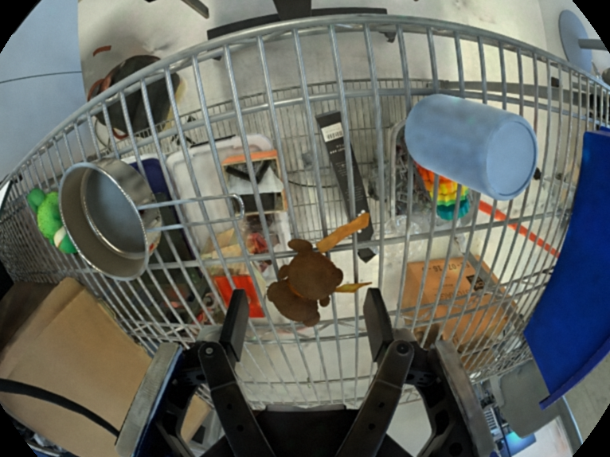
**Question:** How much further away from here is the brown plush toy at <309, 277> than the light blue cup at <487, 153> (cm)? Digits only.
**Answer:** 8.4

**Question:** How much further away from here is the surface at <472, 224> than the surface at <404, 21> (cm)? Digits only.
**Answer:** 6.9

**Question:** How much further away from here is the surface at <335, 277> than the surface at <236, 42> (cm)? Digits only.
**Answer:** 5.1

